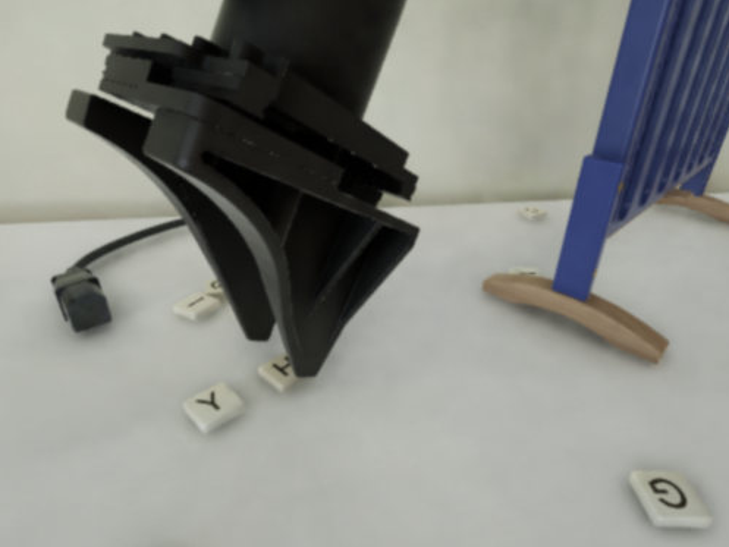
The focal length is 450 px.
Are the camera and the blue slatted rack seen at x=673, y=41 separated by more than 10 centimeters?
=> Yes.
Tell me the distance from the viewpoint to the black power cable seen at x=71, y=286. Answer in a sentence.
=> As far as I can tell, the black power cable seen at x=71, y=286 is 24.2 centimeters from the camera.
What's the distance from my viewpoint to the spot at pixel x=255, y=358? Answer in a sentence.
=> In camera coordinates, the spot at pixel x=255, y=358 has a depth of 22.2 centimeters.
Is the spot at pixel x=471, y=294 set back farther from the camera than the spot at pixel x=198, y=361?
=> Yes.
